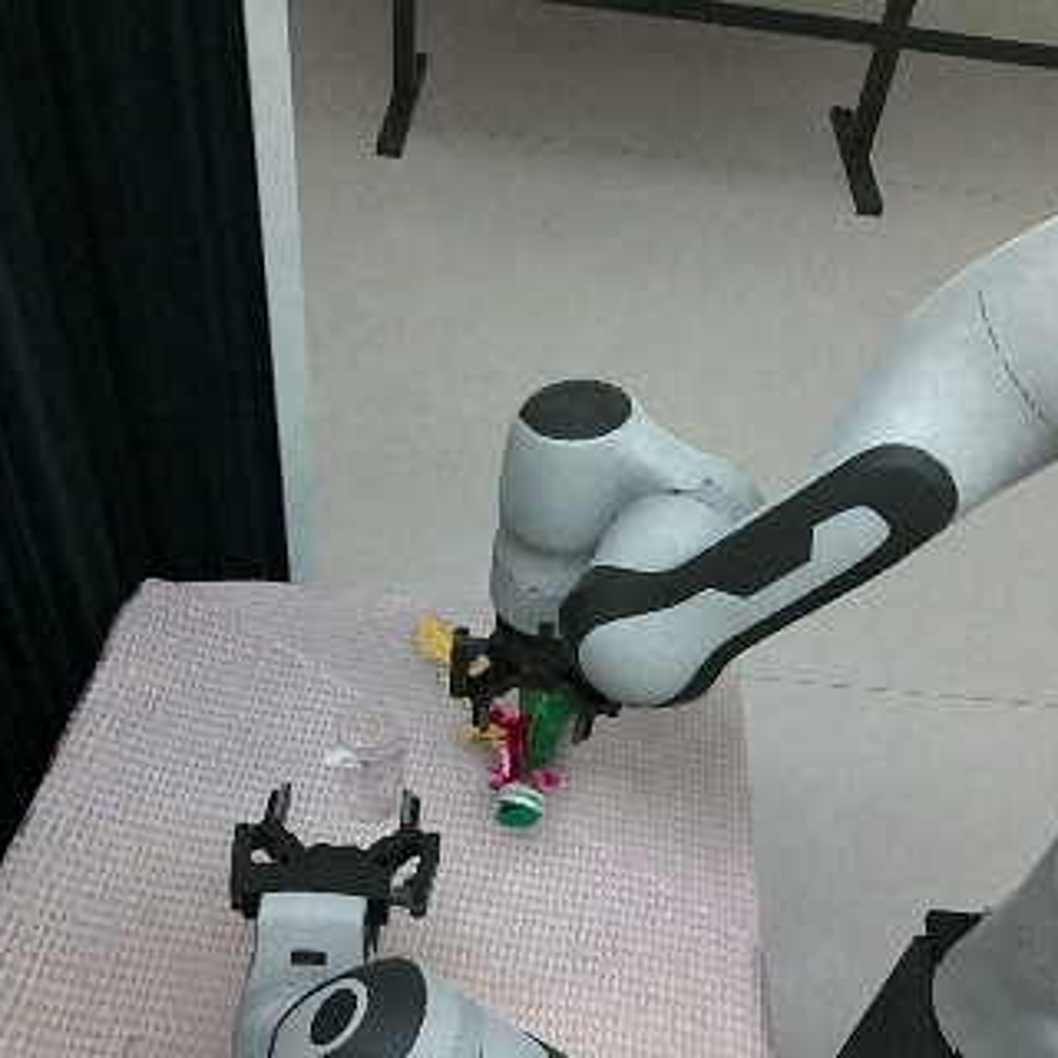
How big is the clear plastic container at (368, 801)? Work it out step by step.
True size: about 11.4 cm
Edge pixels: (366, 698), (366, 823)
Apparent size = 823 - 698 = 125 px
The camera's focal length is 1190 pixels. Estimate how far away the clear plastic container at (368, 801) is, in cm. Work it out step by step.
Depth = focal length * true size / apparent size = 1190 * 11.4 / 125 = 108.5 cm
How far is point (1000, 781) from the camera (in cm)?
206.5
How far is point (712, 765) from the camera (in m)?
1.14
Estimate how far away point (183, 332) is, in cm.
118.3
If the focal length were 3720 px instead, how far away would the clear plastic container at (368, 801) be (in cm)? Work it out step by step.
Depth = focal length * true size / apparent size = 3720 * 11.4 / 125 = 339.3 cm
